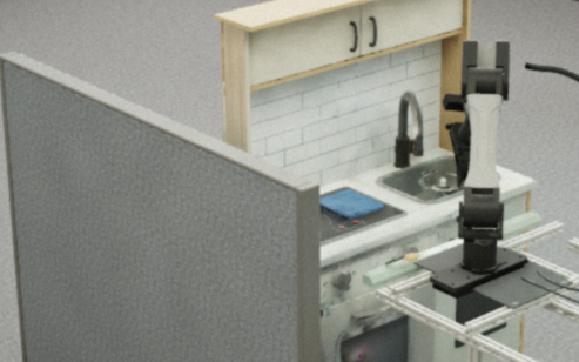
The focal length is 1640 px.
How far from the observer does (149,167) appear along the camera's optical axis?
3.235m

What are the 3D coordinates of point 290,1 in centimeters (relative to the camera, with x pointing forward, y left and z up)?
(325.5, -0.2, 35.5)

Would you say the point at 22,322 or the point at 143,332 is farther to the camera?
the point at 22,322

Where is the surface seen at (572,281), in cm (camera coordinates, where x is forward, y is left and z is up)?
(306.0, -52.7, -18.7)

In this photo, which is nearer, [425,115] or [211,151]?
[211,151]

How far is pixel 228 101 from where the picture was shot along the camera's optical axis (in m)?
3.243

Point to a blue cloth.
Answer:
(350, 209)

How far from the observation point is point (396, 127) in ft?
11.795

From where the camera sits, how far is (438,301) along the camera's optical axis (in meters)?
3.433

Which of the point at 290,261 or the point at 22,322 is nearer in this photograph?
the point at 290,261

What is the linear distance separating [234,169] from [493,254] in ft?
1.652

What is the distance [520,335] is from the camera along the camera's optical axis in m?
3.652

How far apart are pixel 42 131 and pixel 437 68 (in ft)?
2.872

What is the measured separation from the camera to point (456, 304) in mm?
3472

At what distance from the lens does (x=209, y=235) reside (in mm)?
3130

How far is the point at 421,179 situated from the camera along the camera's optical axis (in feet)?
11.615

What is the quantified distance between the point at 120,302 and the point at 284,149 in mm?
477

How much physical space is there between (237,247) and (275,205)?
16.6 centimetres
